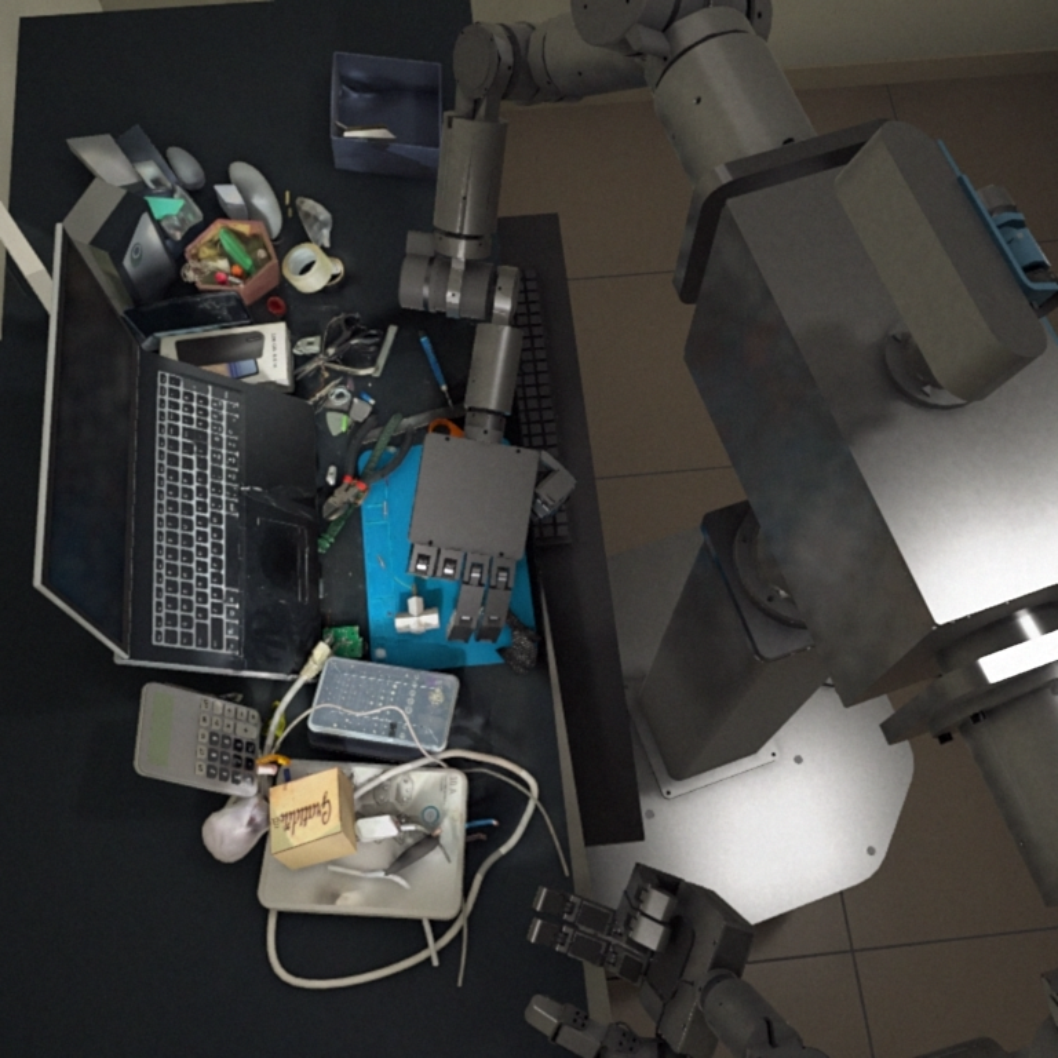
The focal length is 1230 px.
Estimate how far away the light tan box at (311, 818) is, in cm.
131.5
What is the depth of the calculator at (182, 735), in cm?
140.9
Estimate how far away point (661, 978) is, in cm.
114.6
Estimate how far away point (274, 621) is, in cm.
143.1
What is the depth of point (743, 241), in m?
0.838
